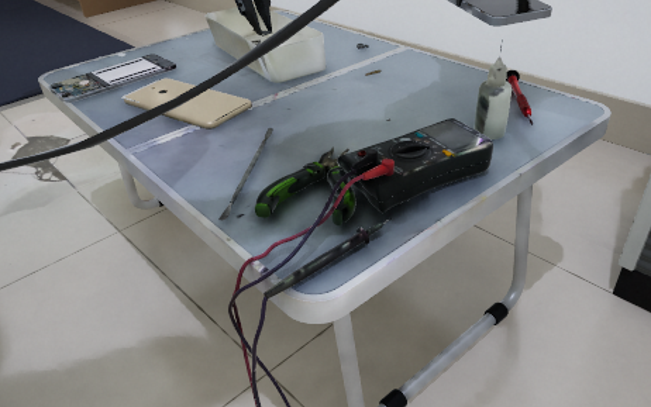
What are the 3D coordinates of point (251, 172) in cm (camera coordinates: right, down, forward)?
(-6.9, -2.9, 48.9)

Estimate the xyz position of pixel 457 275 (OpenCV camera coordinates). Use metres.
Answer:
(0.187, 0.102, 0.731)

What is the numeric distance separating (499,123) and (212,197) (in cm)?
28.0

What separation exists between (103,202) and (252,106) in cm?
47.2

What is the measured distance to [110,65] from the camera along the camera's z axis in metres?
0.752

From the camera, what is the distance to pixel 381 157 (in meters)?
0.439

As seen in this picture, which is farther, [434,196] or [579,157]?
[579,157]

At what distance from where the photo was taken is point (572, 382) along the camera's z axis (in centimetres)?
57.9

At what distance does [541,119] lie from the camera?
0.541 meters

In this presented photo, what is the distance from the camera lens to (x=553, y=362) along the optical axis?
0.602 meters

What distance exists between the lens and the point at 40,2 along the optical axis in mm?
2212

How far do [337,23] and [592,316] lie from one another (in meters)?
1.049

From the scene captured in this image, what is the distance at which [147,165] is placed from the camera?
20.14 inches

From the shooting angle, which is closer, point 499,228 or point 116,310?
point 116,310

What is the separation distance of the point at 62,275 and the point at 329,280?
1.907 feet

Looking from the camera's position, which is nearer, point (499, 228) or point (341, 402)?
point (341, 402)

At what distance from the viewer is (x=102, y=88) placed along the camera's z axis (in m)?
0.668
